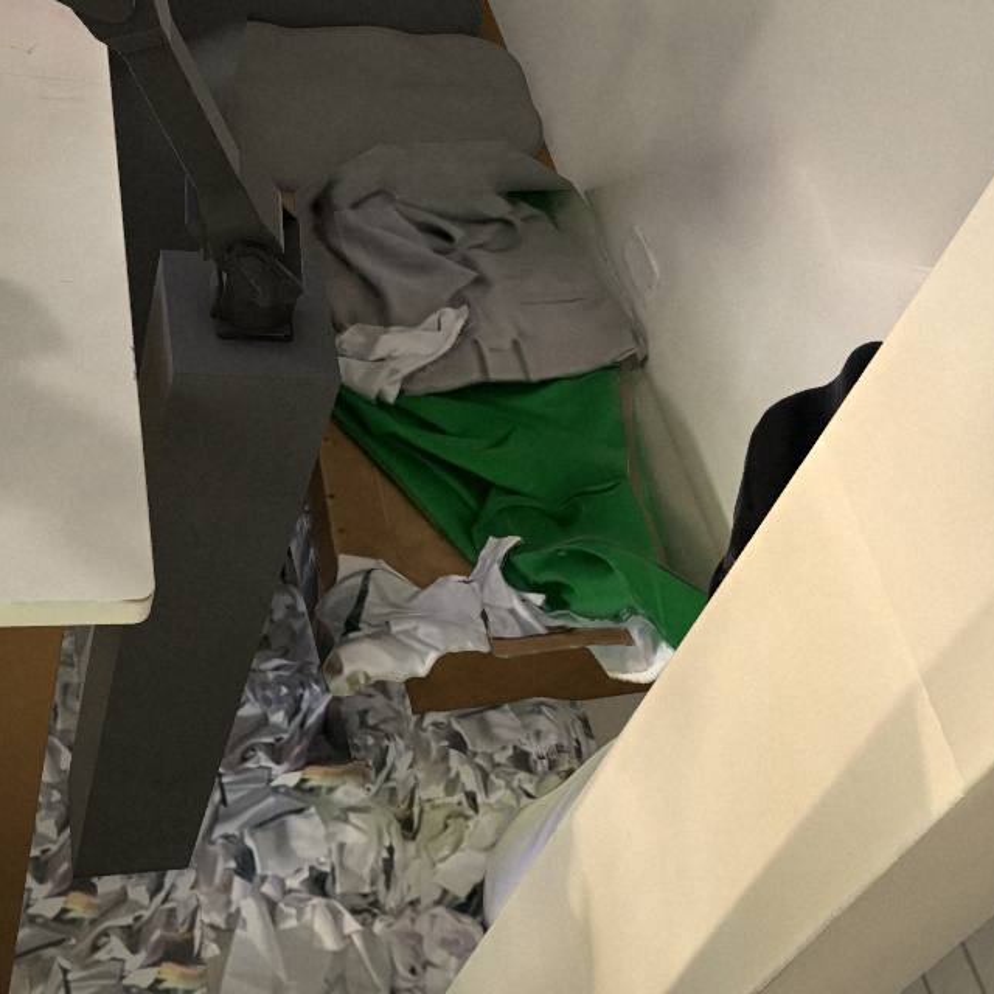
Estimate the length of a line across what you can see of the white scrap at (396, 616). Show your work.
Actual span ≈ 20.0 cm
Edges: (328, 630), (479, 601)
Span in the image = √((479 − 328)² + (630 − 601)²) = 154 px
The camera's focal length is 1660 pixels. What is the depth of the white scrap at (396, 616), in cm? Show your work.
Depth = focal length × actual span / span in the image = 1660 × 20.0 / 154 = 215.6 cm
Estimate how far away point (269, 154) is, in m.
2.539
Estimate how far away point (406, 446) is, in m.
2.299
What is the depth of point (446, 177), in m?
2.582
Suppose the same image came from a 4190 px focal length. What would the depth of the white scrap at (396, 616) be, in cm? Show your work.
Depth = focal length × actual span / span in the image = 4190 × 20.0 / 154 = 544.2 cm
